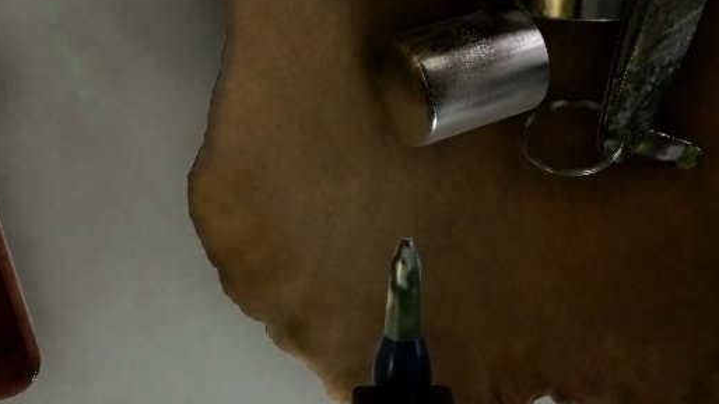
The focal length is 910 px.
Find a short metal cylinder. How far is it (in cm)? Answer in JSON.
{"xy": [476, 77], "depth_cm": 23.1}
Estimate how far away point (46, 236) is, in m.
0.27
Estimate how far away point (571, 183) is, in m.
0.27
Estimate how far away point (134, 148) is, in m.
0.27
